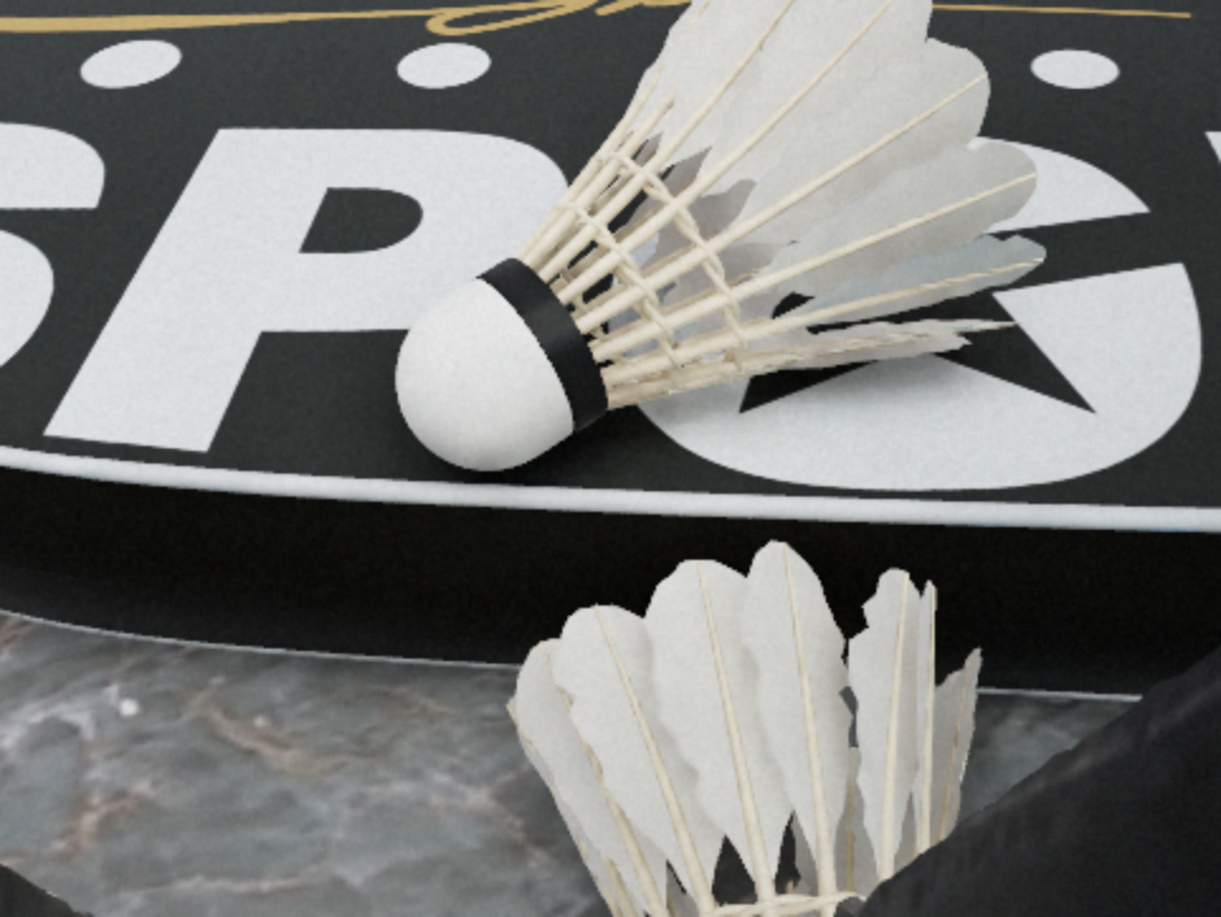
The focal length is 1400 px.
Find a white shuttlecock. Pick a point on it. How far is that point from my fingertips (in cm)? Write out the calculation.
Where the fingertips would meet: at (464, 881), depth ≈ 10.4 cm
White shuttlecock: at (629, 692), depth ≈ 17.1 cm
Forward = object depth − fingertip depth = 17.1 − 10.4 = 6.7 cm
Right of the fingertips ≈ 1.8 cm
Down from the fingertips ≈ -0.2 cm
Distance = √(forward² + right² + down²) = √(6.7² + 1.8² + (-0.2)²) = 6.9 cm
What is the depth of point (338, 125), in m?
0.287
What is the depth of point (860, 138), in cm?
18.3
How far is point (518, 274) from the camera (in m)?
0.193
